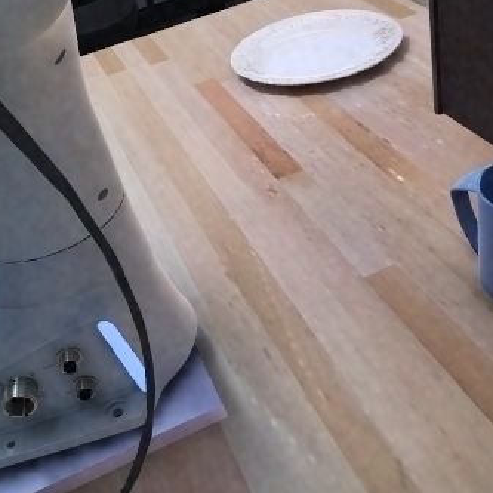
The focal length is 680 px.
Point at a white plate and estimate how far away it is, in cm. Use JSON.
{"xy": [329, 43], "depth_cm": 103.7}
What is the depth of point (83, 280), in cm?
46.0
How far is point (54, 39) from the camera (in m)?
0.353
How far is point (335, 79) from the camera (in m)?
0.909
